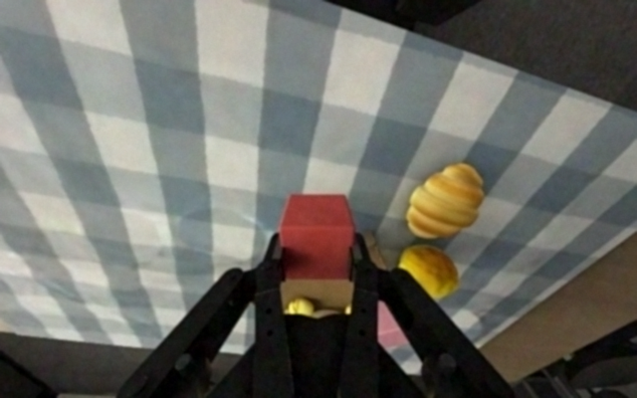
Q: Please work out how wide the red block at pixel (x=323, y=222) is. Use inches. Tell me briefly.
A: That'd be about 1.9 inches.
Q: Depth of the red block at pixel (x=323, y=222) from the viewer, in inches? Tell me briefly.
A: The depth is 4.9 inches.
